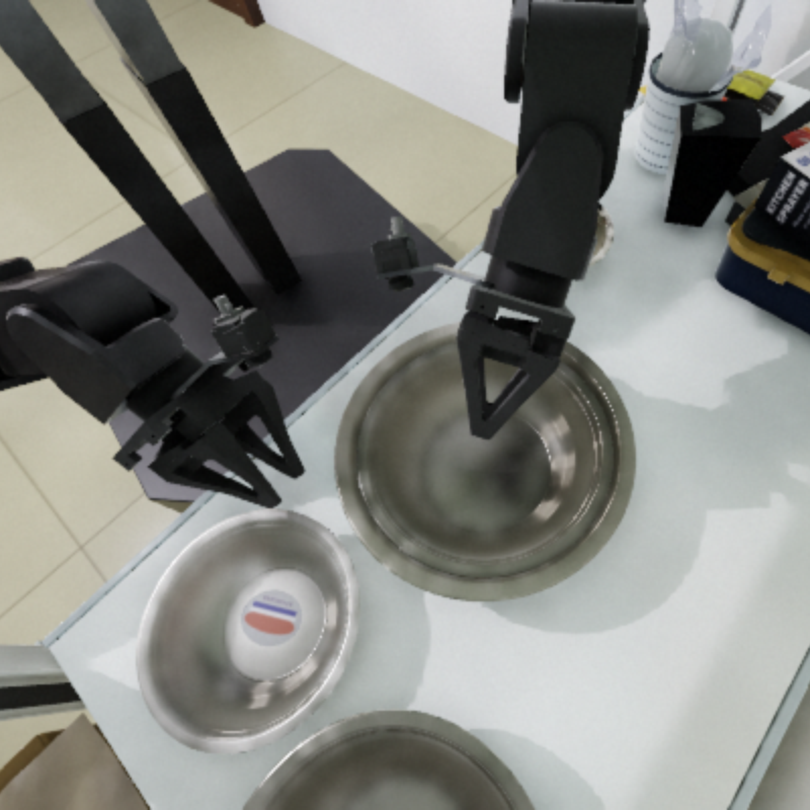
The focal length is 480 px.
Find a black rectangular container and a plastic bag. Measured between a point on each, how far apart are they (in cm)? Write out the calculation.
Black rectangular container: pixel (699, 187), depth ≈ 54.8 cm
Plastic bag: pixel (695, 71), depth ≈ 53.0 cm
Difference across the image ≈ 11.9 cm
Depth difference = 54.8 - 53.0 = 1.8 cm
Total distance = √(difference across the image² + depth difference²) = √(11.9² + 1.8²) = 12.0 cm
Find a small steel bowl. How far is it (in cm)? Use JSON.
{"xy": [272, 665], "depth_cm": 39.7}
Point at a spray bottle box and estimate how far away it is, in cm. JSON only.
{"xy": [806, 191], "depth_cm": 44.9}
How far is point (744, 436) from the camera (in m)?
0.469
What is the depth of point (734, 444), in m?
0.465
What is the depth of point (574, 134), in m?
0.263
